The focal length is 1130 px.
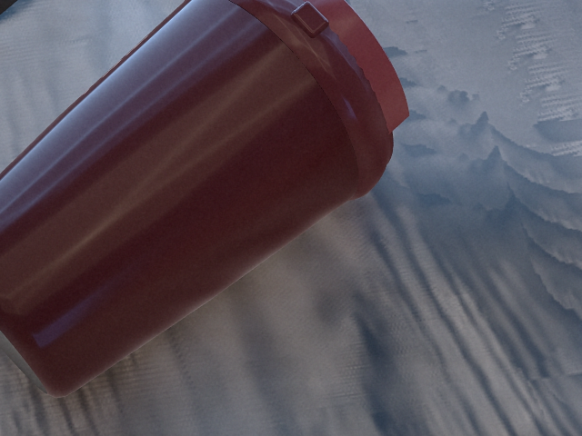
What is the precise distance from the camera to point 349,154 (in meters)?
0.342

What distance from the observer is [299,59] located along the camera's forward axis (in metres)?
0.329

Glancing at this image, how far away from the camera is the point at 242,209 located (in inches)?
12.89

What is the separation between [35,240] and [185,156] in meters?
0.048

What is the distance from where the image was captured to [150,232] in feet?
1.038

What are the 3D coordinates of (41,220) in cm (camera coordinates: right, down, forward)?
(-6.9, 0.1, 31.2)

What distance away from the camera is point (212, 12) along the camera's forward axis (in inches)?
13.34

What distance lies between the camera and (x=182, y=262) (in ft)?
1.060

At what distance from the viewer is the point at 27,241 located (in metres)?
0.310

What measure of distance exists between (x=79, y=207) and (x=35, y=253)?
0.058 feet

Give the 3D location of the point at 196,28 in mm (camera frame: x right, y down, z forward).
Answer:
(-28, -56, 336)

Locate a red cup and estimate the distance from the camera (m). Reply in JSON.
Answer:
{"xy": [77, 205], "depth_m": 0.313}

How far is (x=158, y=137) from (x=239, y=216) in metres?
0.033

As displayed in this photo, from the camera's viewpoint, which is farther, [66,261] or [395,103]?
[395,103]

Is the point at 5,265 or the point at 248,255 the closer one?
the point at 5,265

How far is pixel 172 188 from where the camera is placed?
12.50 inches
